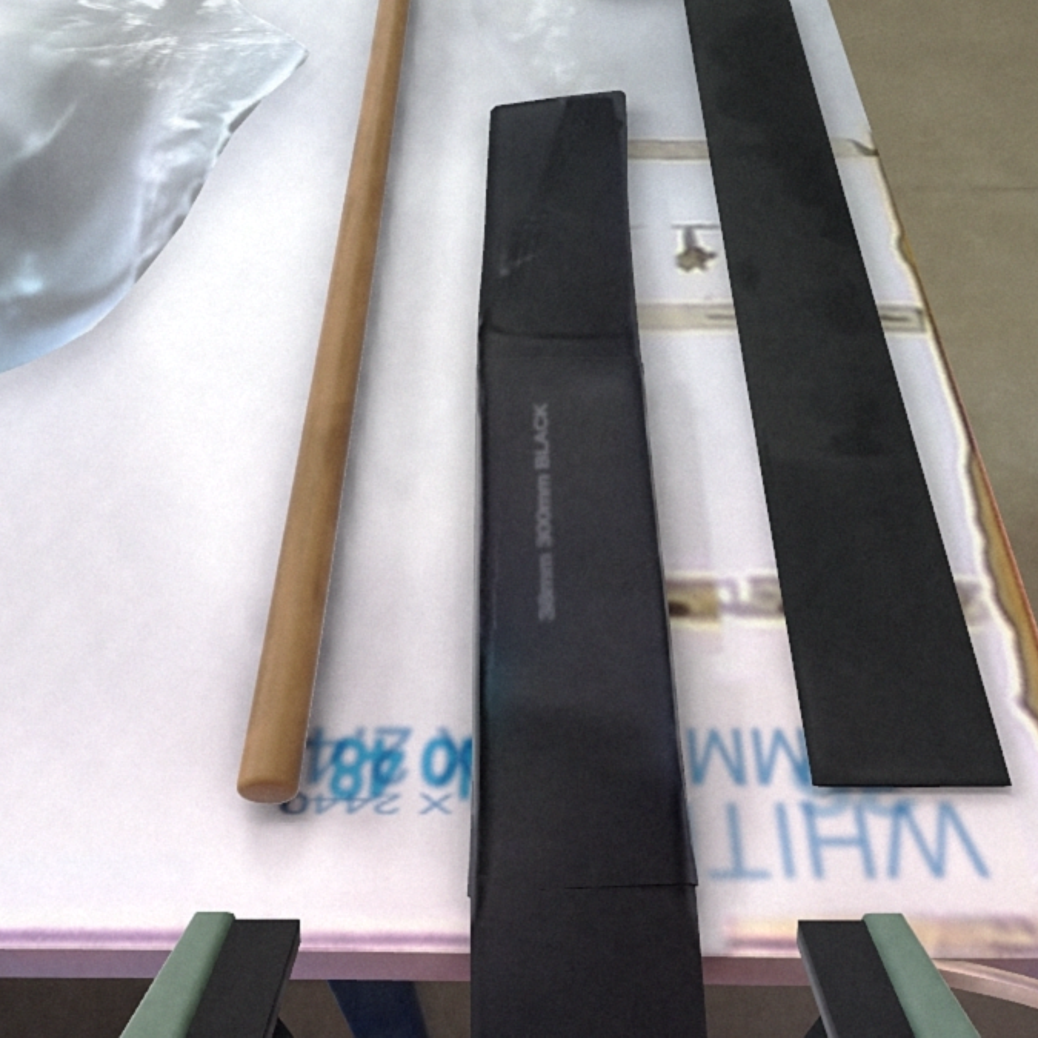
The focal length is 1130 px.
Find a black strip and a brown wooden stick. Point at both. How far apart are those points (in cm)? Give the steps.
Black strip: pixel (555, 262), depth ≈ 29.9 cm
Brown wooden stick: pixel (283, 752), depth ≈ 20.4 cm
Difference in the image plane ≈ 11.6 cm
Depth difference = 29.9 - 20.4 = 9.5 cm
Straight-line distance = √(difference in the image plane² + depth difference²) = √(11.6² + 9.5²) = 15.0 cm
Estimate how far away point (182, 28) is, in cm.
35.5
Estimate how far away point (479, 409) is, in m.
0.261
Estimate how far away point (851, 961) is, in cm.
12.1
